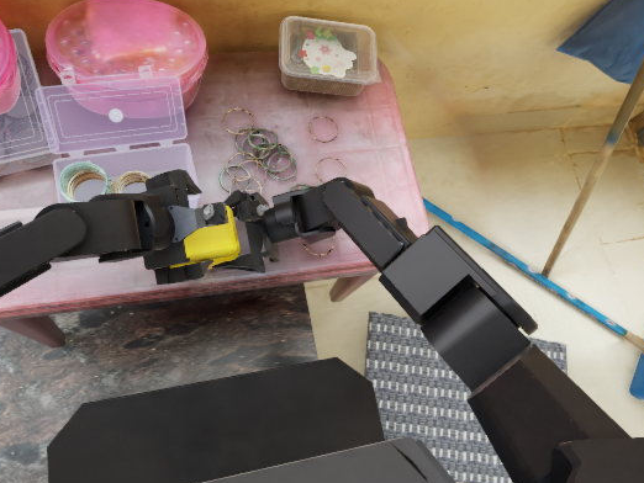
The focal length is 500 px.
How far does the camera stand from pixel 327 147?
3.018ft

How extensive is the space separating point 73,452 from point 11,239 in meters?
0.55

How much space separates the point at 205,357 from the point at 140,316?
7.28 inches

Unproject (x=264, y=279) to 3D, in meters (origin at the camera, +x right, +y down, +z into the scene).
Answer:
(-0.096, 0.063, 0.831)

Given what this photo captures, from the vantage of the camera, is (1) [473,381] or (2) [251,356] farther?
(2) [251,356]

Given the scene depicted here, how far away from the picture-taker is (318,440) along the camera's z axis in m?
0.95

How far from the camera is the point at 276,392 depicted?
96.2 cm

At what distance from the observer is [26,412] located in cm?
105.9

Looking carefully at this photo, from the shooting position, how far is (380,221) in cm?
67.1

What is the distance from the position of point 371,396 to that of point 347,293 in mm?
268

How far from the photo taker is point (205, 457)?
899mm

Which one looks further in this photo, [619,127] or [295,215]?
[619,127]

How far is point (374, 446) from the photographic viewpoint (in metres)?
0.18

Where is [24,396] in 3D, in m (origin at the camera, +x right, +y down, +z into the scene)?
(-0.652, 0.339, 1.067)

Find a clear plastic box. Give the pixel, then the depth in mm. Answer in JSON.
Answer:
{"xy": [344, 89], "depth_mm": 934}

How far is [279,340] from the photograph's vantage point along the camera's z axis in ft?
4.04

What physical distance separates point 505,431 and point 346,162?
60.6cm

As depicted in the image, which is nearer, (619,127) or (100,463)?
(100,463)

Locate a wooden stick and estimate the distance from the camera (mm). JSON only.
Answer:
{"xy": [638, 81], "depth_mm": 996}
